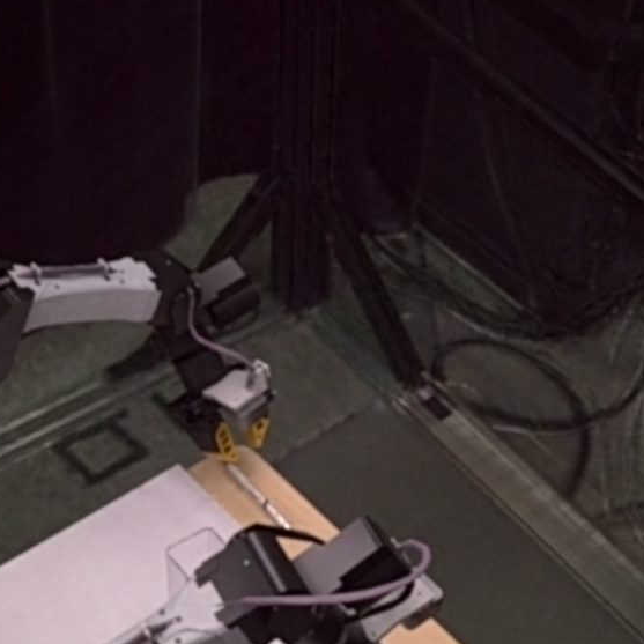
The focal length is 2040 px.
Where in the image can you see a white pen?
[264, 501]

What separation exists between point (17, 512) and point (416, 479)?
650mm

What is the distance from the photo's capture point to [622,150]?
3.380 meters

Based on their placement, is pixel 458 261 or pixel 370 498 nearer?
pixel 370 498

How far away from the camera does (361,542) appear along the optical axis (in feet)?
5.558

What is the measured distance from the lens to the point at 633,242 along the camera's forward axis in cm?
357.4

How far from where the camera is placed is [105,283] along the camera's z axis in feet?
7.484

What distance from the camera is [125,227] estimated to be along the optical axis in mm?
3605

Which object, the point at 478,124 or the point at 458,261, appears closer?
the point at 478,124

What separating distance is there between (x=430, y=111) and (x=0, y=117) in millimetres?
781

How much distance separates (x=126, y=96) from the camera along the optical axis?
3.419 metres

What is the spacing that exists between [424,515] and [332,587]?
64.12 inches

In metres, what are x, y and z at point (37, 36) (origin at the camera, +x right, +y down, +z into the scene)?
(-0.437, -0.438, 3.154)

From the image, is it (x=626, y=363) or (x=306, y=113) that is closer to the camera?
(x=306, y=113)

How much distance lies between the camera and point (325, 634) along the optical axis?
1714mm

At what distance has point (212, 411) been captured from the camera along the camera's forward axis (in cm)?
241.2

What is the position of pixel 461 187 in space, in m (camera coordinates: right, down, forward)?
(0.246, -0.236, 3.592)

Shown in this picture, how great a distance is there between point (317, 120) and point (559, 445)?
0.677 meters
